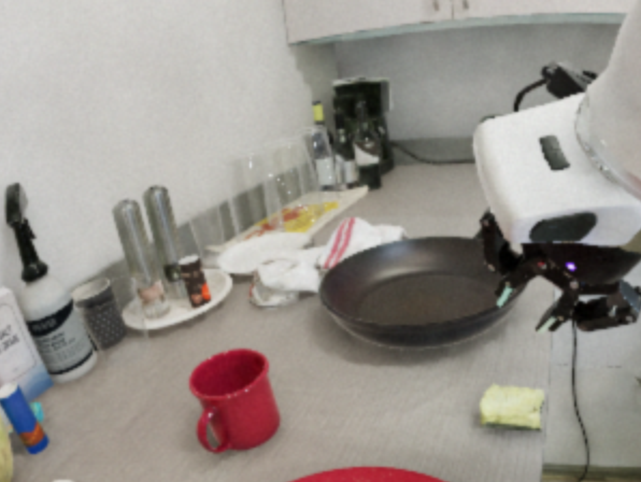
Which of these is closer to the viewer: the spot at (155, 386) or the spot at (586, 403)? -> the spot at (155, 386)
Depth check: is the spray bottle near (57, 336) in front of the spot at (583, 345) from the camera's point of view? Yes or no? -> yes
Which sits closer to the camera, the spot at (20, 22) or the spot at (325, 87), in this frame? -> the spot at (20, 22)
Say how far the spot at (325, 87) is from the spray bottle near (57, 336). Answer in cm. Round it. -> around 132 centimetres
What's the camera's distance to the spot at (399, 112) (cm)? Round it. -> around 173 centimetres
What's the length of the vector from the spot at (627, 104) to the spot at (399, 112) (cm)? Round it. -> around 163 centimetres
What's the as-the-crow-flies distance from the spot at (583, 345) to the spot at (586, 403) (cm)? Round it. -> around 20 centimetres
